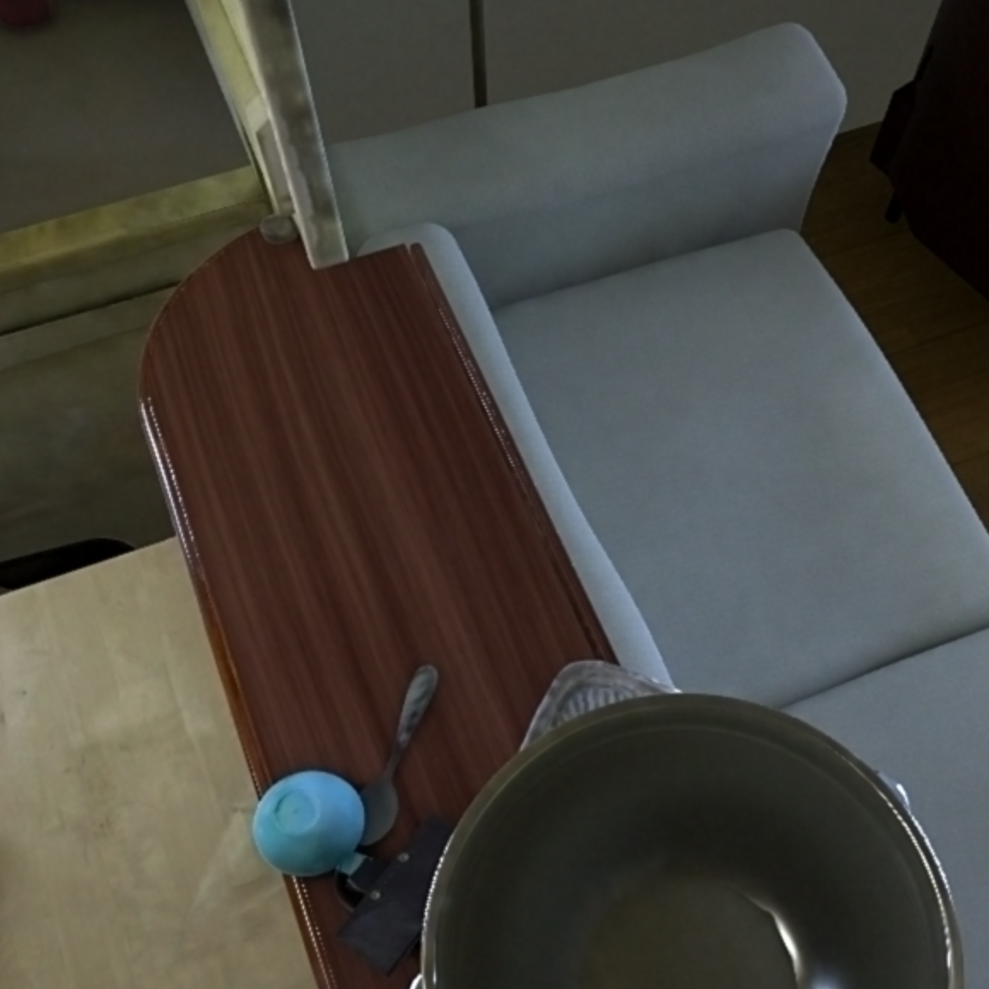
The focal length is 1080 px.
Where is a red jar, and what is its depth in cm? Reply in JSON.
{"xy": [14, 7], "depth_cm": 124.6}
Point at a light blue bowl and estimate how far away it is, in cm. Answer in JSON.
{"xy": [298, 812], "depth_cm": 72.0}
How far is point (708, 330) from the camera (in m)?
1.713
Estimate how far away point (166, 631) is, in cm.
97.1
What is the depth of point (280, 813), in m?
0.720
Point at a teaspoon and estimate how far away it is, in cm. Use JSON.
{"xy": [421, 692], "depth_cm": 79.2}
